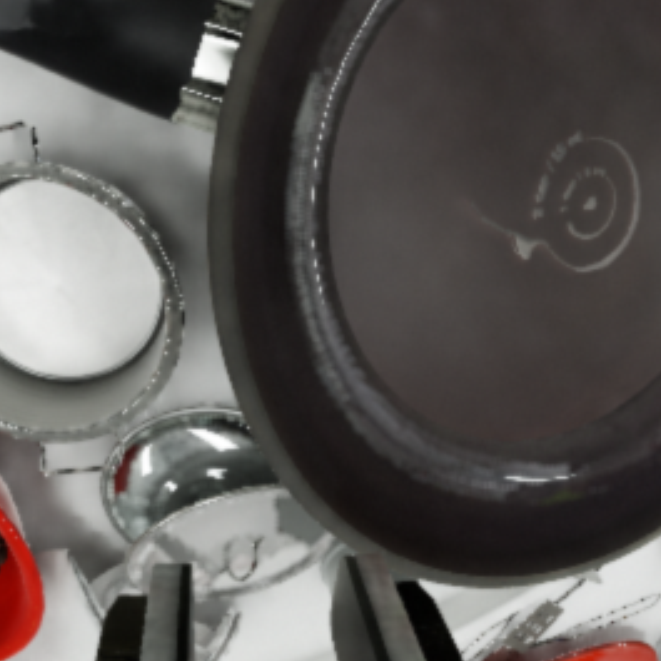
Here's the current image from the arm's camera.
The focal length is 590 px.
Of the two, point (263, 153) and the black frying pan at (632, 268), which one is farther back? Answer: It would be the black frying pan at (632, 268).
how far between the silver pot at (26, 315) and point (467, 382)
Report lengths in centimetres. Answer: They're about 18.2 cm apart.
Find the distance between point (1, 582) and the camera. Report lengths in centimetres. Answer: Depth: 23.4 cm.
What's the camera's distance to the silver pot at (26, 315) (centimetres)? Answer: Somewhere near 20.3 cm.
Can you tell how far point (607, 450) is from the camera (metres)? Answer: Around 0.278 m.
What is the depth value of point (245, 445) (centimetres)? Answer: 23.5 cm from the camera.
